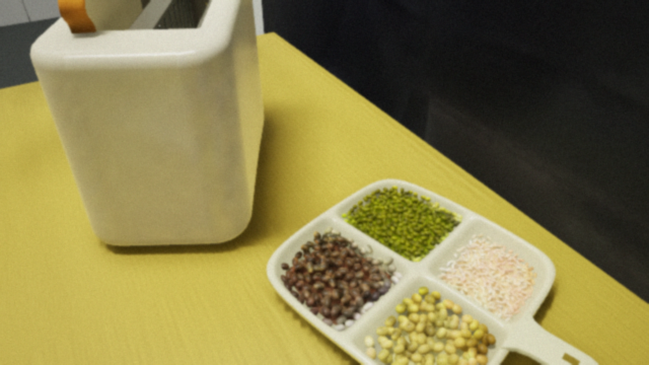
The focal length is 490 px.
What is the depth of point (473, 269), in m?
0.355
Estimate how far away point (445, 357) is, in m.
0.291
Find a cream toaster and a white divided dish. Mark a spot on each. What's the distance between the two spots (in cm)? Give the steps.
Cream toaster: pixel (132, 149), depth: about 32.8 cm
White divided dish: pixel (418, 290), depth: about 33.7 cm
Offset across the image: about 21.4 cm
Depth offset = 33.7 - 32.8 = 0.9 cm
Straight-line distance = sqrt(offset across the image^2 + depth offset^2) = sqrt(21.4^2 + 0.9^2) = 21.4 cm
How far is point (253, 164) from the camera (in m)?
0.424
